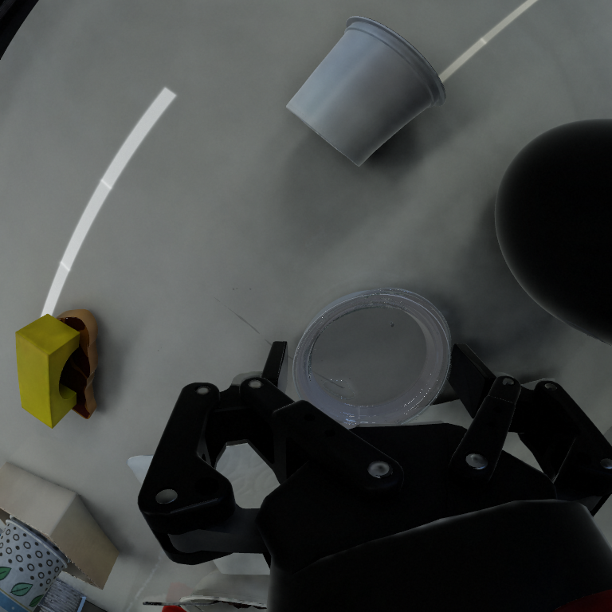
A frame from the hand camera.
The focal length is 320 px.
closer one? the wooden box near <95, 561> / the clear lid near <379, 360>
clear lid

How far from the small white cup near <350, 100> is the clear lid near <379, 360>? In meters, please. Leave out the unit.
0.124

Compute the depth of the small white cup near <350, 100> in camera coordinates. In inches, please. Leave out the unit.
3.5

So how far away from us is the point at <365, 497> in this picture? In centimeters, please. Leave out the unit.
6.4

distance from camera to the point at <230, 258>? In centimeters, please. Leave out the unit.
15.1

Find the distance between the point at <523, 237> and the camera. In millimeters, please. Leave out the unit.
94

